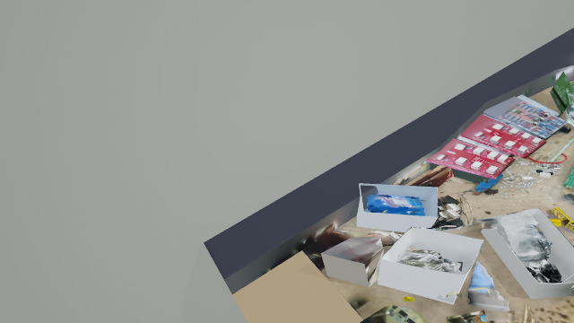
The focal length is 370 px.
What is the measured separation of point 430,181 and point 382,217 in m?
0.181

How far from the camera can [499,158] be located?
95.8 centimetres

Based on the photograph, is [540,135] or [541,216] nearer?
[541,216]

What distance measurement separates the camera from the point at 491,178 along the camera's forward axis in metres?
0.928

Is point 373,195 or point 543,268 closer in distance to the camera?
point 543,268

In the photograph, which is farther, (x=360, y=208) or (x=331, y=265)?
(x=360, y=208)

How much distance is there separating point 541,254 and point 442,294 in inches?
8.37

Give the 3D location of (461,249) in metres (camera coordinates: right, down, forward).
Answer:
(0.370, 0.188, 0.793)

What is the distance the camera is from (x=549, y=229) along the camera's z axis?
30.52 inches

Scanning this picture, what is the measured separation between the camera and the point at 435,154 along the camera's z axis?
3.422 ft

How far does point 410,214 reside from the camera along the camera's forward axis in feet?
2.914

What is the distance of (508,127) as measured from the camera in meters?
1.079

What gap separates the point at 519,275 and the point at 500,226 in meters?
0.138

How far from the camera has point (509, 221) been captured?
0.792 metres

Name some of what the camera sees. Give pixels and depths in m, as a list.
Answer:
- red circuit board (500, 130): 1.079 m
- grey box (360, 266): 0.779 m

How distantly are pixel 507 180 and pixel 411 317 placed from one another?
18.34 inches

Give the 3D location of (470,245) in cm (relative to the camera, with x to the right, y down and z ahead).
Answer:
(38.3, 17.5, 78.0)

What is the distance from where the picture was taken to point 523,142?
3.332 ft
